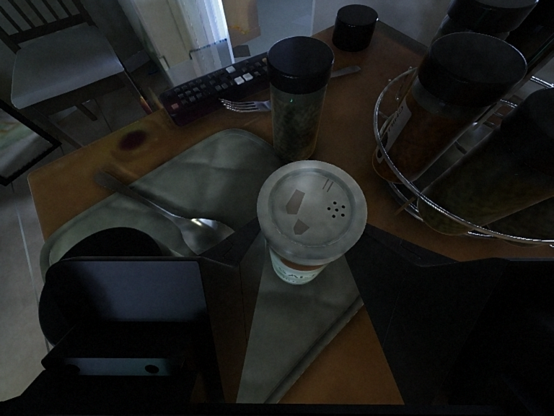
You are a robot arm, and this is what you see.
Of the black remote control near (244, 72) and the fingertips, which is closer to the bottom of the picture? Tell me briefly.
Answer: The fingertips are nearer the bottom of the picture than the black remote control near (244, 72).
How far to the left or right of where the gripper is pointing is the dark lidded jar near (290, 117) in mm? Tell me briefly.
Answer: For the dark lidded jar near (290, 117): 2 mm left.
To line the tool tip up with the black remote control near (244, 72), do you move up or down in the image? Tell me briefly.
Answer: Up, toward the black remote control.
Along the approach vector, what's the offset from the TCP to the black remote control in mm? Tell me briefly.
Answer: 182 mm in the pointing direction.
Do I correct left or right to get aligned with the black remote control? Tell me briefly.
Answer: Should be left.
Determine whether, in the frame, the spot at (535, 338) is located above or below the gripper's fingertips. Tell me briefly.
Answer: In the frame, the spot at (535, 338) is below the gripper's fingertips.
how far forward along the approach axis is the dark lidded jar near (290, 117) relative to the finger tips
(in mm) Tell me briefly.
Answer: Roughly 77 mm.
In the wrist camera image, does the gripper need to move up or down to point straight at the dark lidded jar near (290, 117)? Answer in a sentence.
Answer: Go up.
